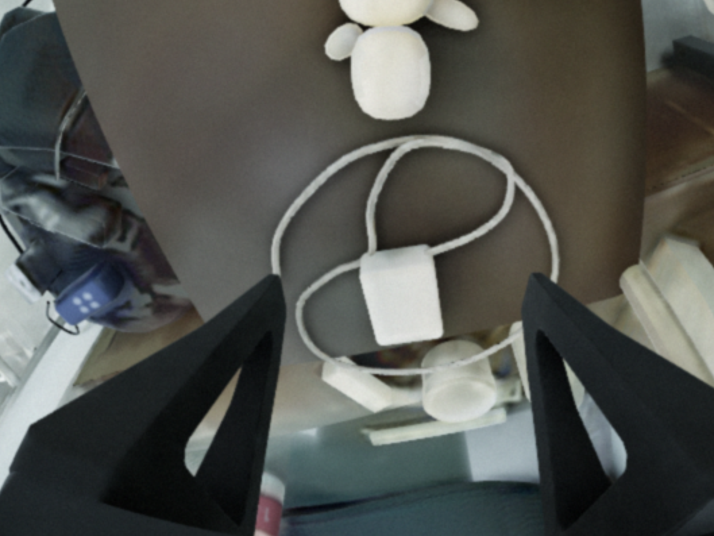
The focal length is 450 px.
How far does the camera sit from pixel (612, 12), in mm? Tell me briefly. Somewhere near 199 mm.
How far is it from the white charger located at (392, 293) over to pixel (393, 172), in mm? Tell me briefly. 78 mm or so.
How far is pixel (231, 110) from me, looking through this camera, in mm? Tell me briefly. Roughly 249 mm.
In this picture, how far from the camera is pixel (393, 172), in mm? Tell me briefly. About 269 mm from the camera.
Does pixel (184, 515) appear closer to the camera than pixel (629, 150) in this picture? yes
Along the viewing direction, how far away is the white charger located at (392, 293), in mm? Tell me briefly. The depth is 293 mm.
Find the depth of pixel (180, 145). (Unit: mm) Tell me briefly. Approximately 264 mm.
